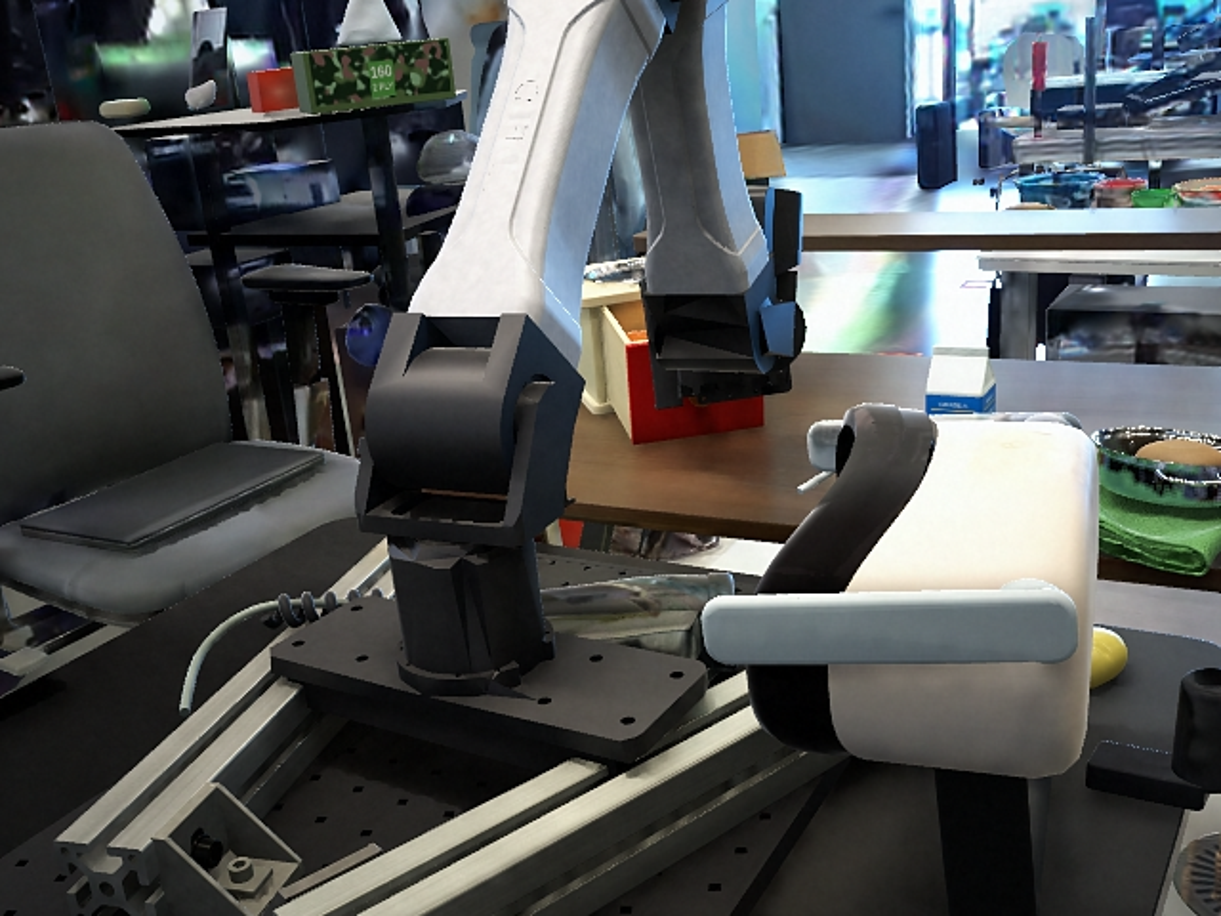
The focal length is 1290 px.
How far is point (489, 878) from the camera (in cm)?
44.5
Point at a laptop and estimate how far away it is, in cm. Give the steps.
Pixel: (191, 495)
Edge pixels: (63, 543), (295, 448)
Size in pixels = sqrt((295 - 63)^2 + (543 - 448)^2) = 251 px
True size: about 36.6 cm
Distance from the camera = focal length * true size / size in pixels = 1290 * 36.6 / 251 = 188.1 cm
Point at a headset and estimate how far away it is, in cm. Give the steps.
Pixel: (863, 653)
Edge pixels: (761, 576), (1094, 598)
Size in pixels = sqrt((1094 - 761)^2 + (598 - 576)^2) = 334 px
True size: about 10.7 cm
Distance from the camera = focal length * true size / size in pixels = 1290 * 10.7 / 334 = 41.3 cm
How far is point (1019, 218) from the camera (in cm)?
122.0
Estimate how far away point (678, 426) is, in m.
1.076
